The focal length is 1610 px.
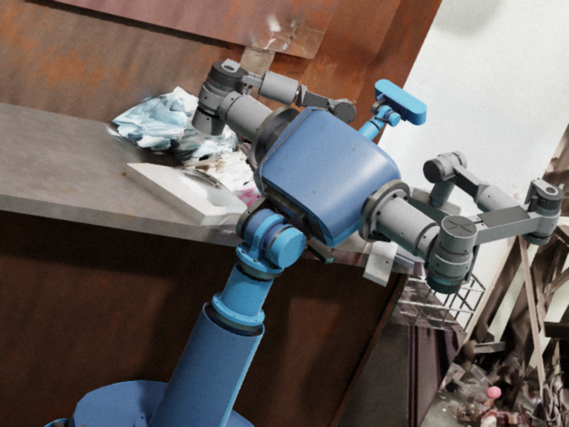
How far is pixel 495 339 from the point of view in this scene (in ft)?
19.25

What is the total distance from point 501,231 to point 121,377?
3.909ft

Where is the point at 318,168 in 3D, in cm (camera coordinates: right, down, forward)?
(8.0, -10.6, 380.3)

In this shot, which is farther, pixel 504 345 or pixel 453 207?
pixel 504 345

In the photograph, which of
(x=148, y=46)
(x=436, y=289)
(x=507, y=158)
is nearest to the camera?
(x=436, y=289)

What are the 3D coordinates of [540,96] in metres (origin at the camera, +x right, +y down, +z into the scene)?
(0.836, -0.384, 5.259)

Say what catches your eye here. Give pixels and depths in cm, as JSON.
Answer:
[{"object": "white rectangular container", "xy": [201, 202], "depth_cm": 408.3}, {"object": "long metal bar", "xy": [320, 253], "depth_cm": 418.6}, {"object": "long grey steel plate", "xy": [382, 256], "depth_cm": 433.4}, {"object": "grey steel mesh cages", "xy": [449, 308], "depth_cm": 478.6}]

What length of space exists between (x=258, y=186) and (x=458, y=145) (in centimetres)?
146.1

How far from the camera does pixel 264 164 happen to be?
385.7cm

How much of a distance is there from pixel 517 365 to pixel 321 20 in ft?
5.27

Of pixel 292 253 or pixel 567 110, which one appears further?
pixel 567 110

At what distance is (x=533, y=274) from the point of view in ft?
18.37

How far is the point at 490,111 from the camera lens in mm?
5205

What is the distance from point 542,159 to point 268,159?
1.79m

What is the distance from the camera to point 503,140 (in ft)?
17.36

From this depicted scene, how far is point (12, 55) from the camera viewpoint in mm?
4240

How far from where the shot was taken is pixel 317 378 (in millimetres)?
4616

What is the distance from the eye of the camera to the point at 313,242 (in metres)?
4.23
